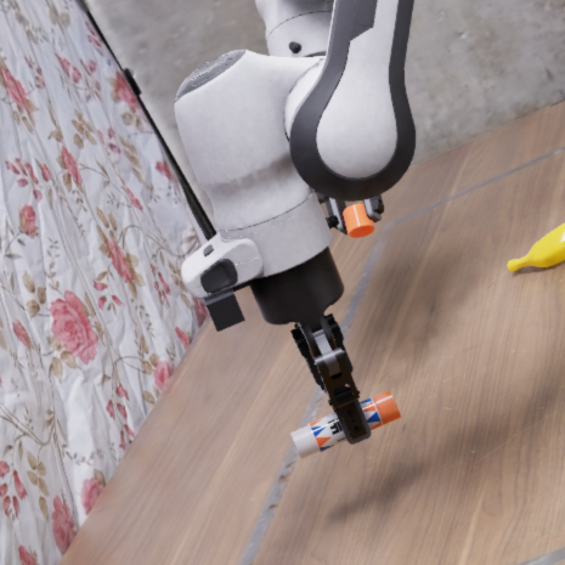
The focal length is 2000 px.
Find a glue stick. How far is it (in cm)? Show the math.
Location: (320, 440)
Endpoints: (295, 446), (341, 426)
Apparent size = sqrt((341 - 295)**2 + (446 - 426)**2) = 50 px
Physical size ~ 4.3 cm
Distance = focal length * physical size / apparent size = 2000 * 4.3 / 50 = 172.0 cm
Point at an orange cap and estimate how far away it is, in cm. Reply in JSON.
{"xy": [359, 224], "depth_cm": 195.8}
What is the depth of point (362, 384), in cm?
209.0
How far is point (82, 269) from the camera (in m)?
2.373
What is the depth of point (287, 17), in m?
2.022
